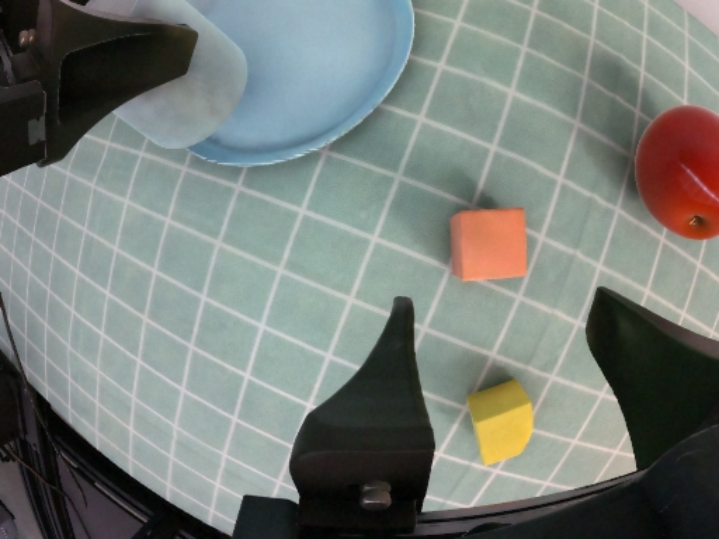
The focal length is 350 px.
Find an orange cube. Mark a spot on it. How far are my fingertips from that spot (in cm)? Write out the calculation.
Where the fingertips would meet: pixel (506, 310), depth ≈ 11.7 cm
Orange cube: pixel (476, 247), depth ≈ 16.1 cm
Forward = object depth − fingertip depth = 16.1 − 11.7 = 4.4 cm
Right of the fingertips ≈ 0.4 cm
Down from the fingertips ≈ -2.5 cm
Total distance = √(forward² + right² + down²) = √(4.4² + 0.4² + (-2.5)²) = 5.1 cm
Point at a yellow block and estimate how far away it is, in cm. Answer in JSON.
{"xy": [492, 413], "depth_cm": 17.0}
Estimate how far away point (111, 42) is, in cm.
7.8
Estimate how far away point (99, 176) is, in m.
0.223
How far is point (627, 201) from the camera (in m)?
0.177
